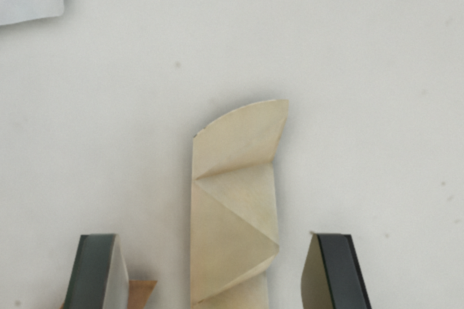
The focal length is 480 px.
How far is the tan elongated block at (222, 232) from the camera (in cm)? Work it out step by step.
True span ≈ 2.2 cm
Edge pixels: (190, 230), (278, 236)
Apparent span = √((278 - 190)² + (236 - 230)²) = 88 px
Distance from the camera = focal length × true span / apparent span = 480 × 2.2 / 88 = 12.0 cm
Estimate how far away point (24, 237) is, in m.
0.15
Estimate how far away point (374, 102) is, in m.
0.13
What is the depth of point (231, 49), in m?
0.13
